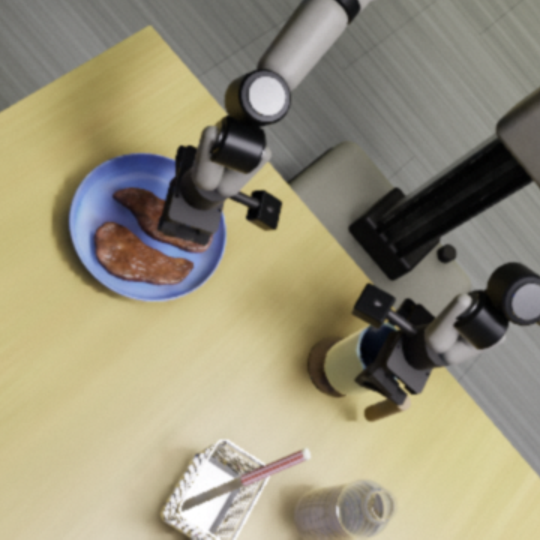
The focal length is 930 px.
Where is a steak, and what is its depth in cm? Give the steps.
Pixel: (135, 263)
Edge pixels: (93, 238), (179, 283)
Size in pixels = √((179 − 93)² + (283 − 238)²) = 97 px
True size ≈ 12.7 cm
Distance = focal length × true size ÷ size in pixels = 930 × 12.7 ÷ 97 = 121.8 cm
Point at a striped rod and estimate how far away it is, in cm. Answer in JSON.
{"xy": [263, 470], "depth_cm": 113.2}
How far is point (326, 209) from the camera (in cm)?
206.0
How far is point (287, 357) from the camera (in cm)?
132.0
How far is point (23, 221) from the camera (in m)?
1.198
